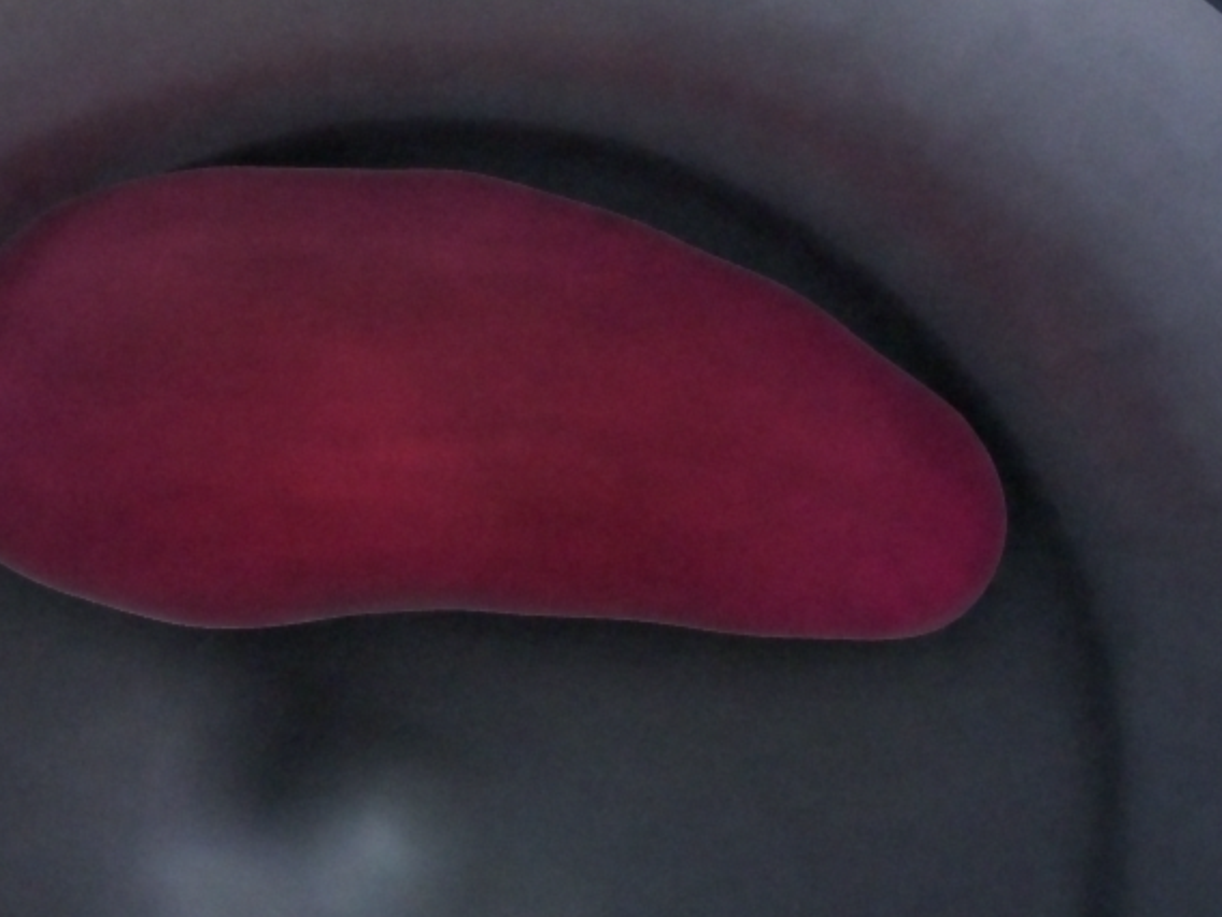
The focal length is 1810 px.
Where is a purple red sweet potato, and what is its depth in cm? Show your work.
Location: (106, 401)
Edges: (448, 609), (455, 170)
Size in pixels = √((455 - 448)² + (609 - 170)²) = 439 px
Real size ≈ 4.2 cm
Depth = focal length · real size / size in pixels = 1810 · 4.2 / 439 = 17.3 cm
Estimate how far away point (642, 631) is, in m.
0.201
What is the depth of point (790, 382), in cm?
17.1
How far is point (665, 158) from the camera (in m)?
0.202
